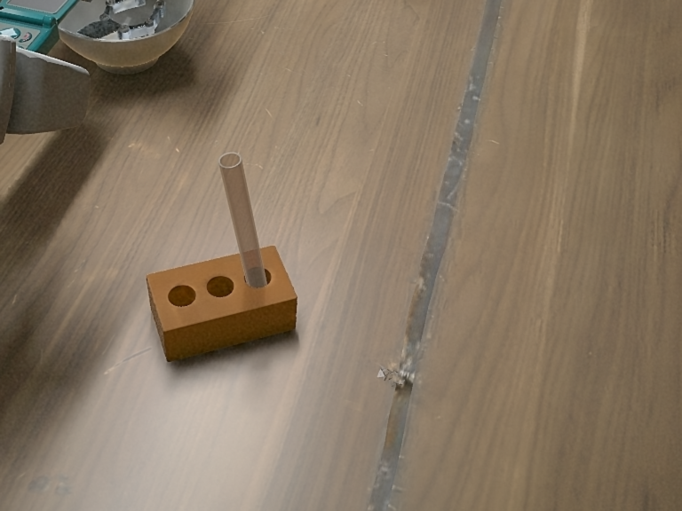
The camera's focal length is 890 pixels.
depth order the clear test tube seen at column 239, row 205 vs the surface at column 507, row 335 - farther:
surface at column 507, row 335
distance from camera to the orange brown block seen at column 193, row 291 (cm):
64
Distance (the orange brown block seen at column 193, row 291, the clear test tube seen at column 239, row 205) (cm):
9
